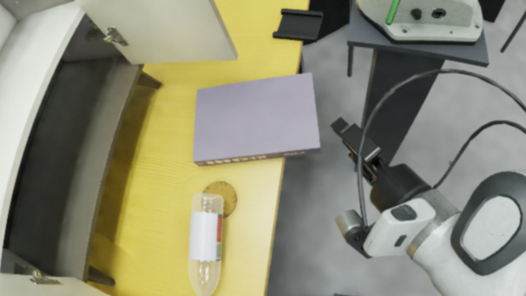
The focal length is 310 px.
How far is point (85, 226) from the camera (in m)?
0.481
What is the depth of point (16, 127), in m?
0.342
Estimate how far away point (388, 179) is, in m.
0.394
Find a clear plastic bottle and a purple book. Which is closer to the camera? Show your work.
Clear plastic bottle: at (207, 213), depth ~ 53.7 cm
Purple book: at (228, 121), depth ~ 62.8 cm
Comparison: 53.7 < 62.8
Closer: clear plastic bottle
